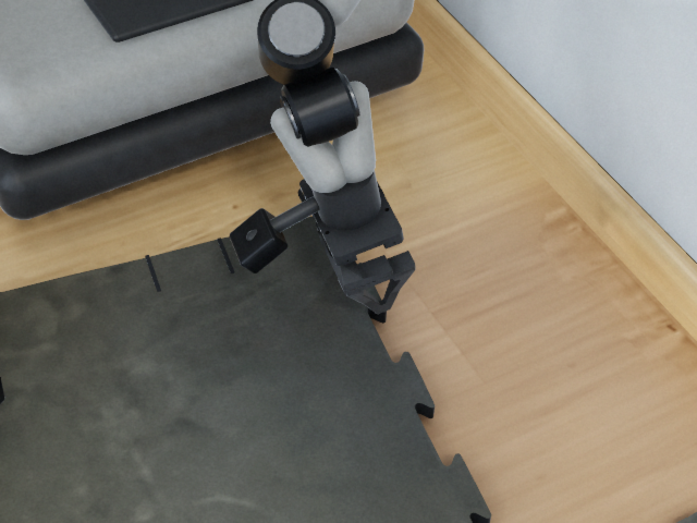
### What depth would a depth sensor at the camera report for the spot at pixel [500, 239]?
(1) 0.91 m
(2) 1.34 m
2

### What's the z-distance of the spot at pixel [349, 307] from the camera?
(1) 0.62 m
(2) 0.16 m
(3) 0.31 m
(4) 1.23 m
4

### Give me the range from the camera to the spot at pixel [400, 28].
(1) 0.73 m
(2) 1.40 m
2

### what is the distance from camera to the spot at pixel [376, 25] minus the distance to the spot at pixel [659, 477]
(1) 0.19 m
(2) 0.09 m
1

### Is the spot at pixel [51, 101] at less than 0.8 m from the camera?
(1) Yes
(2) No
2

